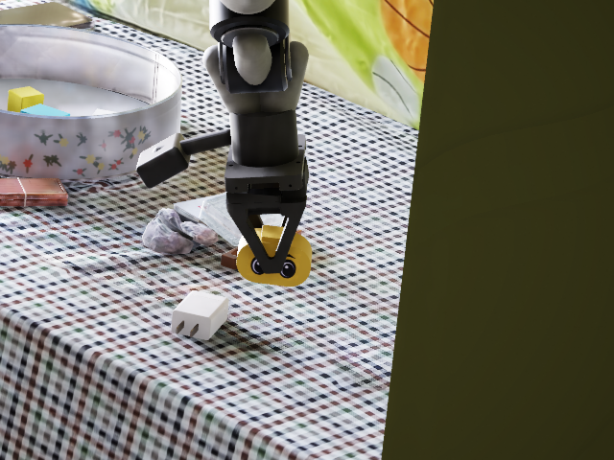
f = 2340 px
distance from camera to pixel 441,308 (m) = 1.3
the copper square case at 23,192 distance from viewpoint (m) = 2.2
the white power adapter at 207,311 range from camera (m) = 2.0
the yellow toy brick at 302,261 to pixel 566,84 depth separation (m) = 0.7
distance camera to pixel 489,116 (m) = 1.3
